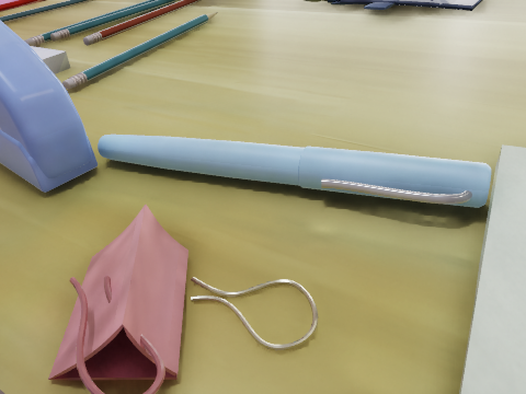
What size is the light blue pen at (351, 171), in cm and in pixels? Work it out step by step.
Physical span ≈ 14.3 cm
Opposite edges: (97, 146), (489, 186)
Apparent span = √((489 - 97)² + (186 - 146)²) = 394 px
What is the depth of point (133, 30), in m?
0.40
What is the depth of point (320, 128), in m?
0.21
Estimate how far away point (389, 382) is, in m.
0.10
